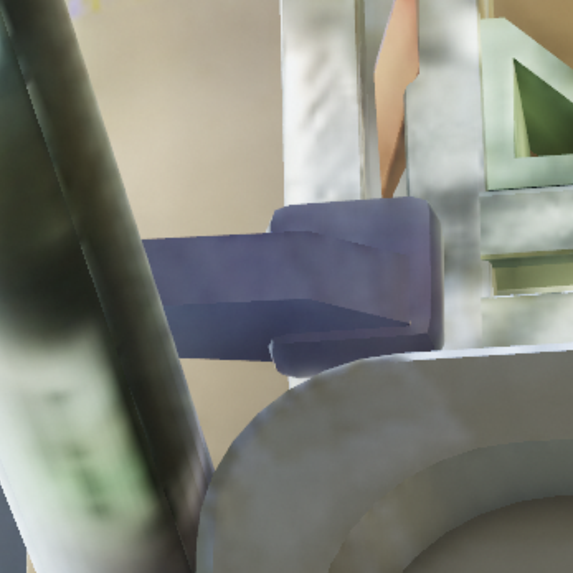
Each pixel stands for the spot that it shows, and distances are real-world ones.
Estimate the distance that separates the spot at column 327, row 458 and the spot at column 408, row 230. 16.4 centimeters
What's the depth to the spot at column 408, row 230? 87.4 centimeters
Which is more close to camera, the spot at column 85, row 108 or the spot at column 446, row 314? the spot at column 85, row 108
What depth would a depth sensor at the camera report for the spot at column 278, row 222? 88.0 centimeters
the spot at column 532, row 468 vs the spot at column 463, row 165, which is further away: the spot at column 463, row 165
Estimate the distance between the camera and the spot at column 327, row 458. 71.4 centimeters
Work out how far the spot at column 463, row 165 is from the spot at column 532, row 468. 19.2 centimeters
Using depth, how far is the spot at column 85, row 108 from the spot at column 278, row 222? 16.3 centimeters
